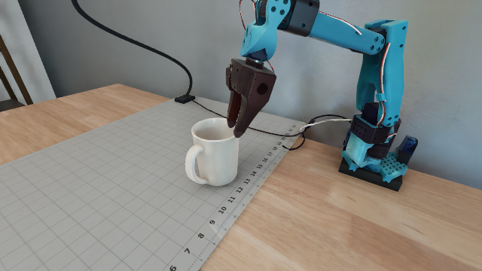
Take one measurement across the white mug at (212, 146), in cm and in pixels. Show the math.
True size ~ 11.8 cm
Edges: (210, 185), (214, 118)
Size in pixels = sqrt((214 - 210)**2 + (185 - 118)**2) = 67 px
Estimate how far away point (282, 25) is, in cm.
24.8
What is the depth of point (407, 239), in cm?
29.3
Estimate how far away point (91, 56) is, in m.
1.258
